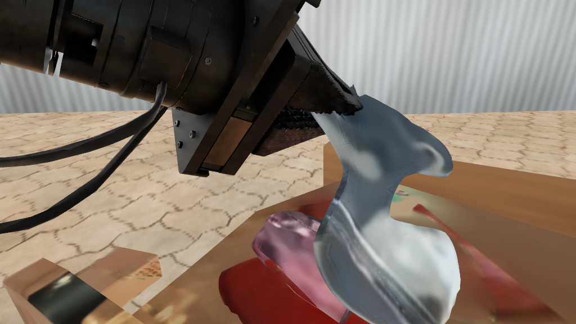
**Which has the lower depth value, the surface at <309, 242> or the surface at <413, 302>?**
The surface at <413, 302>.

**Estimate the real-world distance between the surface at <286, 218> and the surface at <133, 7>.**
201 millimeters.

**Tell me the distance between the camera and the surface at <286, 218>.**
271 millimeters.

**What's the length of the vector from the surface at <309, 242> to the surface at <454, 261>?**
109 millimeters.

